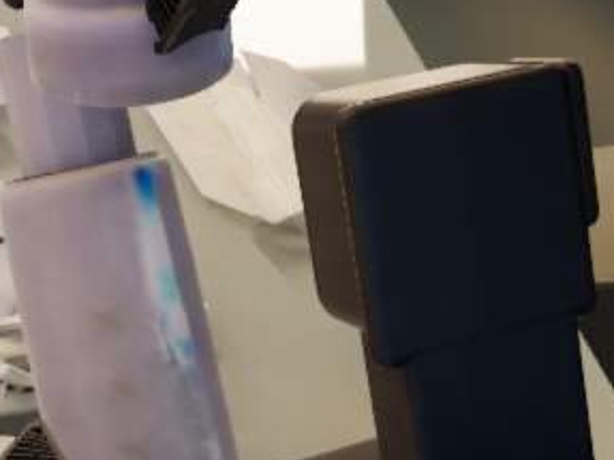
Which one is less deep in the scene, pixel column 418, row 172 or pixel column 277, row 127?
pixel column 418, row 172

distance from camera to pixel column 593, row 319 (inches)? A rough figure will do.
~42 inches

How far back from the lens is pixel column 476, row 208 (inches)? A rough figure will do.
~9 inches

